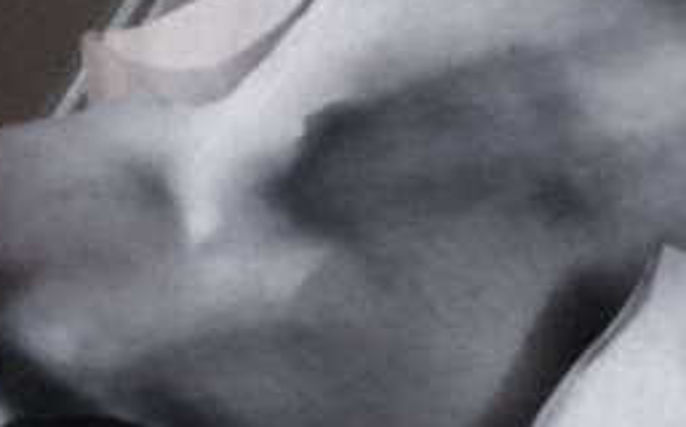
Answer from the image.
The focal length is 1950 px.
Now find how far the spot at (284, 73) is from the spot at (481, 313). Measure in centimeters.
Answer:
Roughly 1.4cm in a straight line.
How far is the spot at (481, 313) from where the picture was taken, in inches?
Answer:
3.2in.
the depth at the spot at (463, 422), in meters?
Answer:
That's 0.083m.
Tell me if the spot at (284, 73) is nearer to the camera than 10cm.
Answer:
yep
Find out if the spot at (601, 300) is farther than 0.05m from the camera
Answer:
yep
